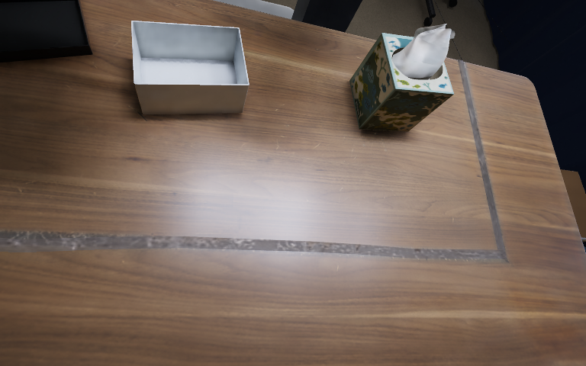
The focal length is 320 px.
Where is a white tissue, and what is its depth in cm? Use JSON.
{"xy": [413, 59], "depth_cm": 49.8}
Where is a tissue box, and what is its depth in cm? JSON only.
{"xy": [400, 111], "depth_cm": 56.0}
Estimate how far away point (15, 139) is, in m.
0.440
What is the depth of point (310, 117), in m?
0.586
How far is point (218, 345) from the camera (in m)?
0.421
